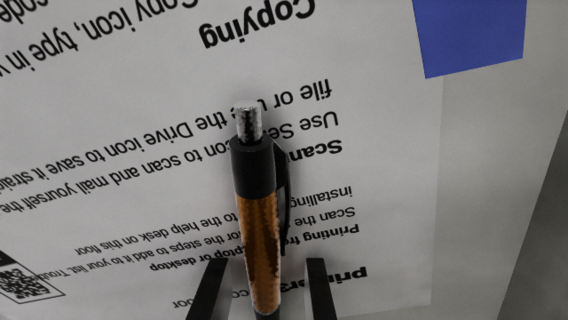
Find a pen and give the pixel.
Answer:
[257,178]

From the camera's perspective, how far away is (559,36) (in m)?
0.05

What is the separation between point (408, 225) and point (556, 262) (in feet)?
0.25

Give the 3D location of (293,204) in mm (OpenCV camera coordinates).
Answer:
(3, 15, 79)

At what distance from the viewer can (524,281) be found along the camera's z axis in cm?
12.3

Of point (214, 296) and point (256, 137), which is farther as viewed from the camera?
point (214, 296)

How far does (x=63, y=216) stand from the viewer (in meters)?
0.08

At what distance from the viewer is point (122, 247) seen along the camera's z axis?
9.2 cm

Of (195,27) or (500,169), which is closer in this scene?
(195,27)

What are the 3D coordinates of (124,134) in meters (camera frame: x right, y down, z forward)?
(-0.045, -0.007, 0.066)

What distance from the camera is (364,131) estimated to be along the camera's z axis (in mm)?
65

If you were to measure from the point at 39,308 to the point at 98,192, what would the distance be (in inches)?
3.76

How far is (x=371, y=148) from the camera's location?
2.68 inches

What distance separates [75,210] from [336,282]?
0.343 ft

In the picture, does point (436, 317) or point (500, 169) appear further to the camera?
point (436, 317)

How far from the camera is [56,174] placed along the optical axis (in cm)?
7.3

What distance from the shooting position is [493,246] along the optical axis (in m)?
0.09

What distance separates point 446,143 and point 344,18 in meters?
0.04
